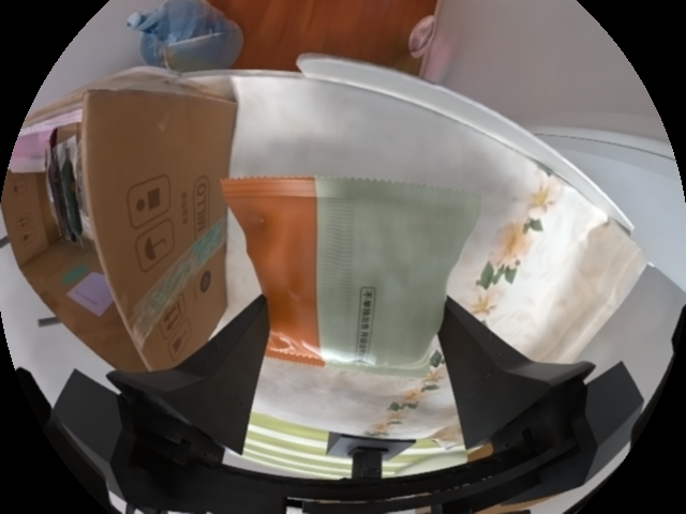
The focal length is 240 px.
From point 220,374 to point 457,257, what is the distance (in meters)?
0.10

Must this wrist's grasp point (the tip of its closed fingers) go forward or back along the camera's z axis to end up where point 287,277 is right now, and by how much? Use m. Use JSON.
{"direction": "back", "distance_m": 0.021}

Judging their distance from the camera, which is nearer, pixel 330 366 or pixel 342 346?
pixel 342 346

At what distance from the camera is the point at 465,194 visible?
0.293 feet

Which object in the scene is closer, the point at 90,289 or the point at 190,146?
the point at 190,146

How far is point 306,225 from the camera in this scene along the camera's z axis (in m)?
0.10

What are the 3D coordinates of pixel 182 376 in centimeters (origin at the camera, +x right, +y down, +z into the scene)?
(-4.8, 3.6, 5.4)

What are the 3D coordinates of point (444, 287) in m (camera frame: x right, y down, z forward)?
(0.044, 0.013, 0.097)

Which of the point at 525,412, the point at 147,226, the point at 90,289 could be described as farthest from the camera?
the point at 90,289

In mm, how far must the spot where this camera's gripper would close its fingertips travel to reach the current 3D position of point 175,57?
840

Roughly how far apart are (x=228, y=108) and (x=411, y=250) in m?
0.13

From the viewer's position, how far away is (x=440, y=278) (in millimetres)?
94

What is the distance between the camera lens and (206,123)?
0.10 meters

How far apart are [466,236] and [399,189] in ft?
0.12

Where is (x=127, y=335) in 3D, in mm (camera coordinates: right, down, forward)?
(-172, 63, 128)

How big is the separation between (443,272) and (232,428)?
104mm

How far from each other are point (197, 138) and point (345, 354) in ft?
0.42

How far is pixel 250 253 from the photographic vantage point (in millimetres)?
97

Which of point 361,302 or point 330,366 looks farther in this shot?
point 330,366

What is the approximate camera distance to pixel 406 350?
10.0 centimetres

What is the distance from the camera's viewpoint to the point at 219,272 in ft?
0.54

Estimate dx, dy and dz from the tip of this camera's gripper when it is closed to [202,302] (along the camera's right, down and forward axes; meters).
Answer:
(-0.102, 0.009, 0.030)

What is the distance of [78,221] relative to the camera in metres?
0.12

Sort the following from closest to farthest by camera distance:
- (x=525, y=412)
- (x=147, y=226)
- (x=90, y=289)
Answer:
(x=525, y=412)
(x=147, y=226)
(x=90, y=289)

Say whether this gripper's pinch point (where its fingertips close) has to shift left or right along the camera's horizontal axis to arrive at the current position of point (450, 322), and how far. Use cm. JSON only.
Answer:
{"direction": "right", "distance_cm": 4.1}

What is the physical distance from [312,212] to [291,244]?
0.051 ft

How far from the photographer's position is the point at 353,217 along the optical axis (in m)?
0.09
